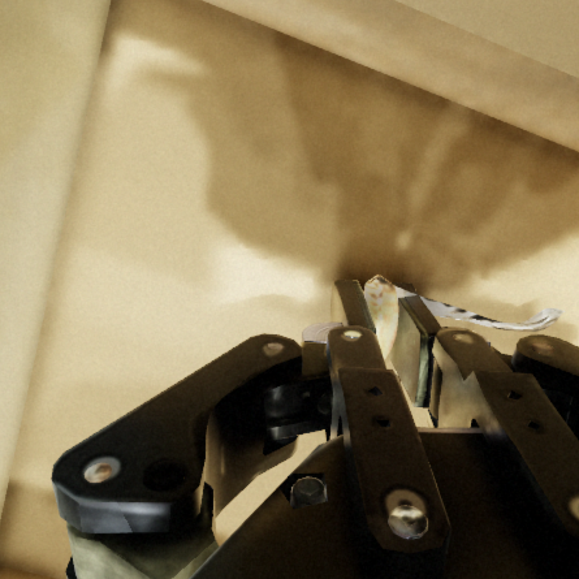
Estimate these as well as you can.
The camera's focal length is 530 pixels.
Question: How far does the spot at pixel (x=410, y=528) lie from the point of view of this shot?
Answer: around 6.8 centimetres

Question: In three-dimensional space, how far apart are the spot at pixel (x=63, y=98) and the spot at pixel (x=410, y=528)?
Answer: around 12.3 centimetres

Question: Depth check: is the spot at pixel (x=556, y=303) in front of the spot at pixel (x=259, y=511) from the camera's point of view?
Answer: no

Question: Need depth of the spot at pixel (x=63, y=98) from the camera.
Answer: around 13.1 centimetres

Question: Estimate the real-world distance between the spot at pixel (x=259, y=511) and the spot at pixel (x=422, y=306).
Answer: around 8.7 centimetres

